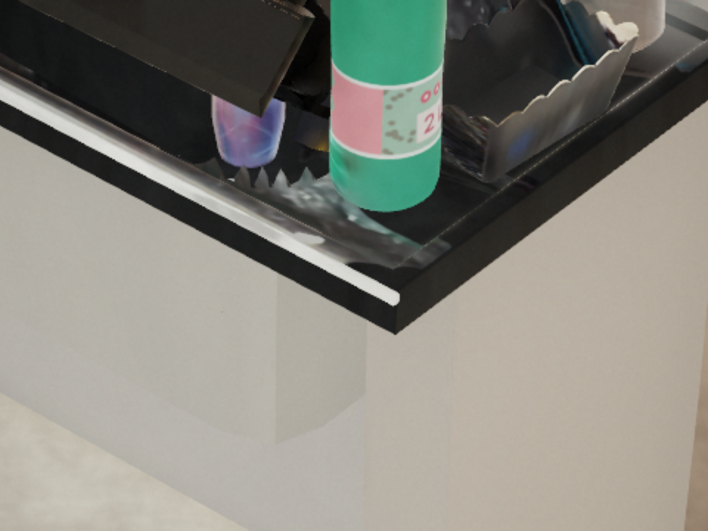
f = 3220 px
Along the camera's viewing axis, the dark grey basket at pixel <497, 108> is 2.63 m out.
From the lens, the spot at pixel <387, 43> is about 2.41 m away.
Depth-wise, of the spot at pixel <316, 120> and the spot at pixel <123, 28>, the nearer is the spot at pixel <123, 28>.
